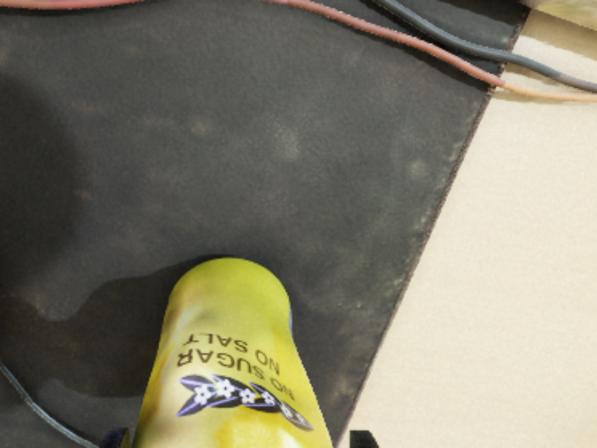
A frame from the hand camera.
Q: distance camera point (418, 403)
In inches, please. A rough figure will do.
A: 11 inches
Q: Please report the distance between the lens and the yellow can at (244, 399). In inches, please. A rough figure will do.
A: 4 inches
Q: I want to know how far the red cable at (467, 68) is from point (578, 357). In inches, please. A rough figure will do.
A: 8 inches
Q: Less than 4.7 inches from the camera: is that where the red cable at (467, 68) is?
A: no
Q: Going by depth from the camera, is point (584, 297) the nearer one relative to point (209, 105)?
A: no
